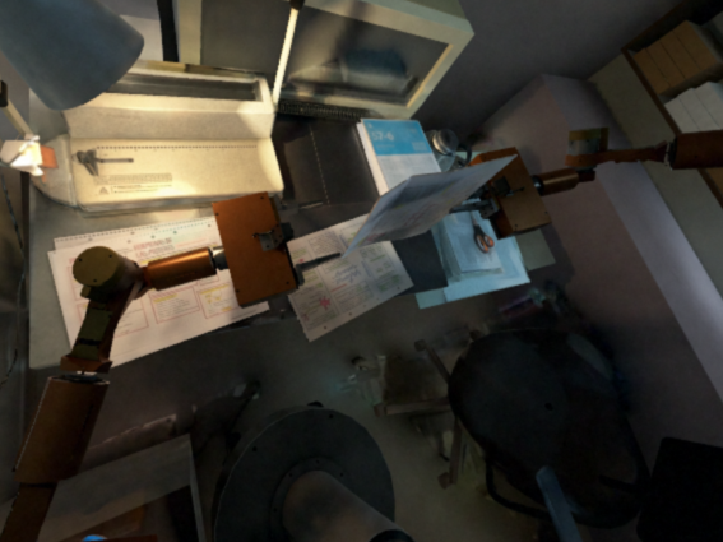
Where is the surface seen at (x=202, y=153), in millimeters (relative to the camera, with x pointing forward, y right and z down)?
(619, -326, -239)

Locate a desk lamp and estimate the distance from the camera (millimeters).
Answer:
[32,0], 240 millimeters

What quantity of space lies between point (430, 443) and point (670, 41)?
1.97 metres

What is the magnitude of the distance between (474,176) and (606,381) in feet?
5.17

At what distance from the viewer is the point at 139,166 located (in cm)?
55.7

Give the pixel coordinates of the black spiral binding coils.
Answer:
(301, 110)

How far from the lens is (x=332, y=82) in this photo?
79.0cm

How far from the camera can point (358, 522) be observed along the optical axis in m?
0.68

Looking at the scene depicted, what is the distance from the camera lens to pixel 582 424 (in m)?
1.44

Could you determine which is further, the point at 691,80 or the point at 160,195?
the point at 691,80

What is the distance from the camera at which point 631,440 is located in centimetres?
156.0

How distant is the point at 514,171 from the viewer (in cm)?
60.4

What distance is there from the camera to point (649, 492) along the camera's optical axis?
1.21 m

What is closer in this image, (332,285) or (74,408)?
(74,408)

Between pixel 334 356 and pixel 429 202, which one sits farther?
pixel 334 356

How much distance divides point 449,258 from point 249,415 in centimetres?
94.8

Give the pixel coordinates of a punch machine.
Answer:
(182, 129)

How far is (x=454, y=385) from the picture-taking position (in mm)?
1262

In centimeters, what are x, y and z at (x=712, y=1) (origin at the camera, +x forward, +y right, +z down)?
(135.0, 138.1, -107.6)

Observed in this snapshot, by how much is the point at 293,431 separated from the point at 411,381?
76.5 cm
